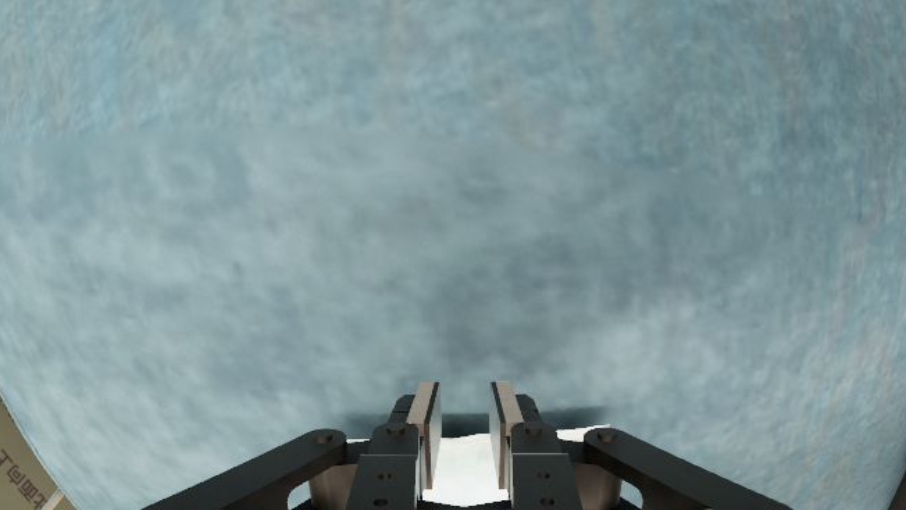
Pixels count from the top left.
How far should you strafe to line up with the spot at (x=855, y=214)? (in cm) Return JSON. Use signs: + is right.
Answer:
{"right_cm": 18.1}
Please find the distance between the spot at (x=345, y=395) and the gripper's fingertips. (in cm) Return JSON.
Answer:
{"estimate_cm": 5.5}
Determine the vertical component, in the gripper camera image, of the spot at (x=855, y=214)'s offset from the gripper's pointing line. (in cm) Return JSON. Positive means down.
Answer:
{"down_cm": -7.6}
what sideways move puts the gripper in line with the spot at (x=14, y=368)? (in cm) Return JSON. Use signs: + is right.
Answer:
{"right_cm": -27.1}
